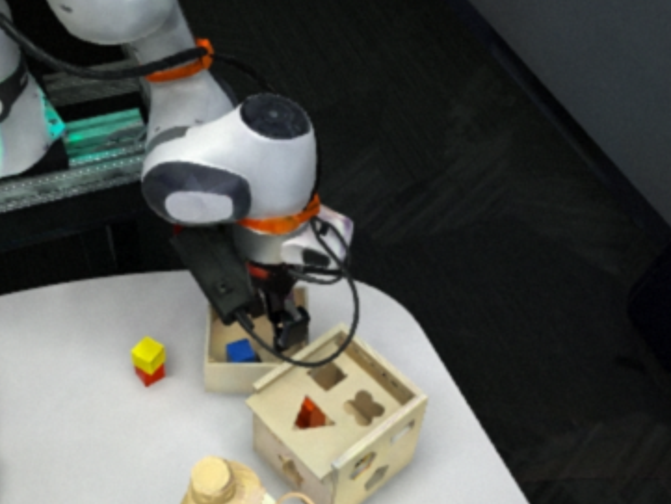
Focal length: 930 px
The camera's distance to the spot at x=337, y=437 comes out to 1.01m.
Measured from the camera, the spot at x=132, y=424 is 1.15m away.
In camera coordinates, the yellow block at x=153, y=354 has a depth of 1.16m.
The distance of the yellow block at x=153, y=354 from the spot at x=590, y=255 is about 1.57m.
